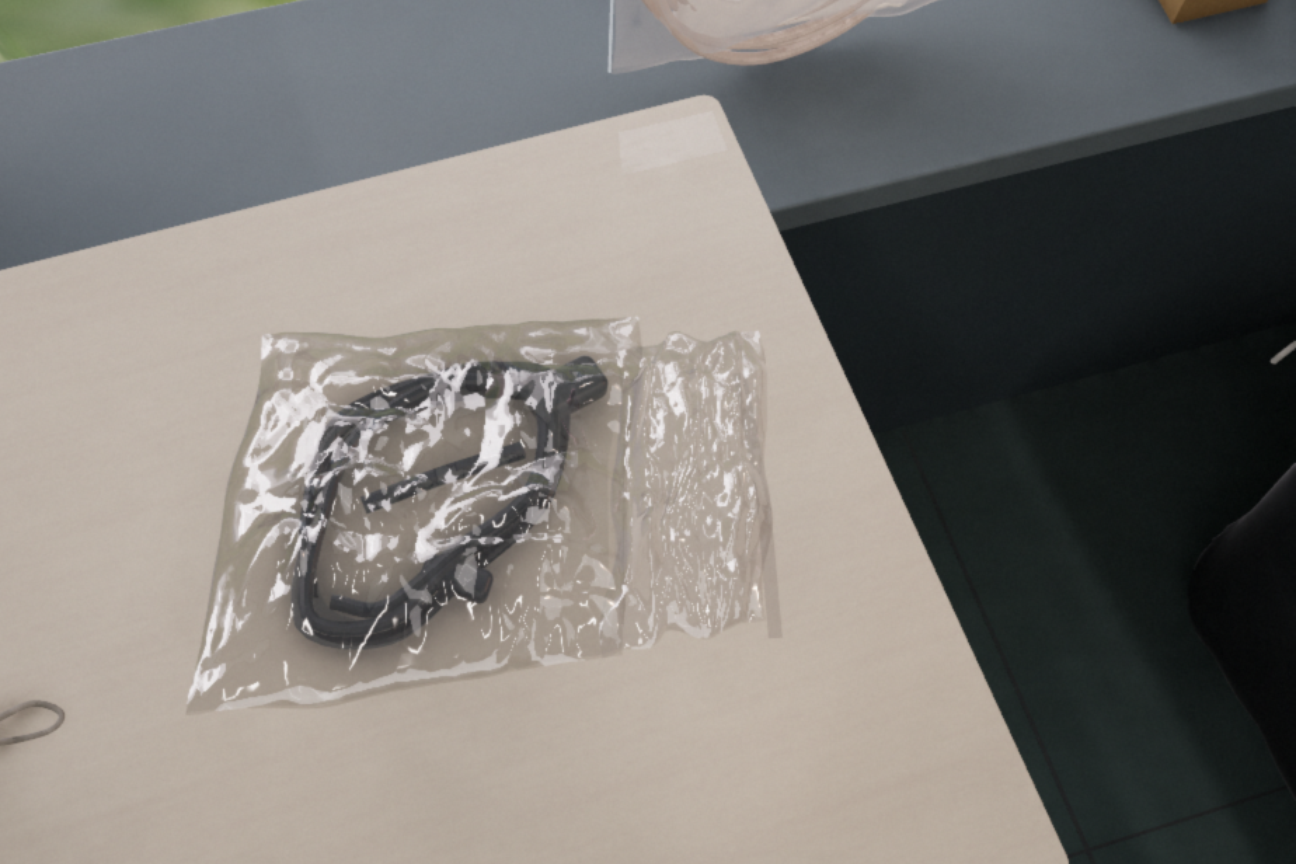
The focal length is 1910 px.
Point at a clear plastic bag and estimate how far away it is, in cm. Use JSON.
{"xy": [478, 466], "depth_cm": 79.1}
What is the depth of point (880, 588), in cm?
81.3
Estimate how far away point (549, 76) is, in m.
1.332
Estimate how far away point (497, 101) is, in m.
1.320
